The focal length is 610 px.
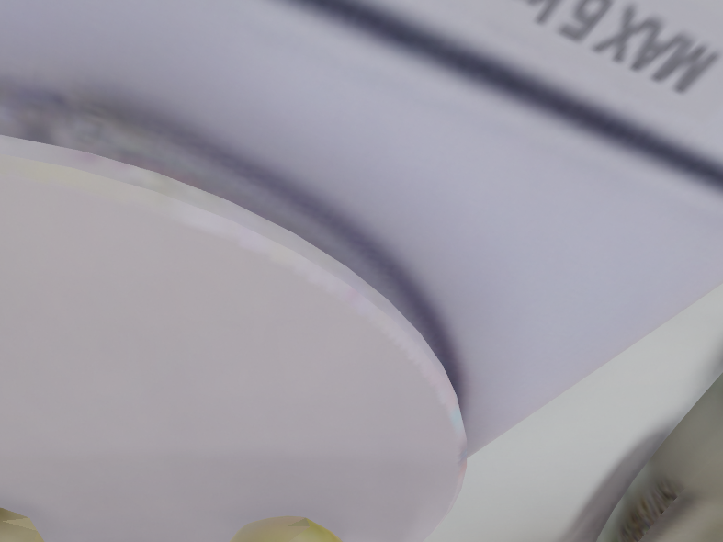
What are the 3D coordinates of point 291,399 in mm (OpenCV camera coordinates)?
(-9, 16, 73)

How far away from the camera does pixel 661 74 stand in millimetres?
60

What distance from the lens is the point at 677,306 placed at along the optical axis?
3.27 inches

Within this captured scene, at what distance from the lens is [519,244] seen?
0.073 metres

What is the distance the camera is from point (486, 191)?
67mm

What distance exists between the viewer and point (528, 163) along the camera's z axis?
0.065m

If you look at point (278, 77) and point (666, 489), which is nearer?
point (278, 77)

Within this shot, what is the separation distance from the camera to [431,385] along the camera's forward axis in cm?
7.3

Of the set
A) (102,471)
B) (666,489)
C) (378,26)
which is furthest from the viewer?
(666,489)

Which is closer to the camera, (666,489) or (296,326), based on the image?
(296,326)

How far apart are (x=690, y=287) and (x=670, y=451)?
6.5 cm

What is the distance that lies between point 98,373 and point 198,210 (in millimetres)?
27

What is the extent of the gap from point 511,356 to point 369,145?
0.135 ft

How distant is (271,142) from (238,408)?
33mm

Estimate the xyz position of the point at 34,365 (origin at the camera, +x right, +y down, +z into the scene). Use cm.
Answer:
(-3.7, 1.1, 6.5)

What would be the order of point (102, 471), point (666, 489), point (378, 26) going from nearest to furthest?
1. point (378, 26)
2. point (102, 471)
3. point (666, 489)

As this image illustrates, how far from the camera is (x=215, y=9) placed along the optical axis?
5.1 cm

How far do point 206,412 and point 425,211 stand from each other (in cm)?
3.6

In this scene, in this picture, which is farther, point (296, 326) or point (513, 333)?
point (513, 333)

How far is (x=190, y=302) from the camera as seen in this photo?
0.196 ft

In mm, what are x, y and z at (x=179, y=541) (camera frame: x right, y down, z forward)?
(-31, 47, 101)

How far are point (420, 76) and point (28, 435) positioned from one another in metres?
0.066

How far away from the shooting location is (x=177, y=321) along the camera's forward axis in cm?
6.1
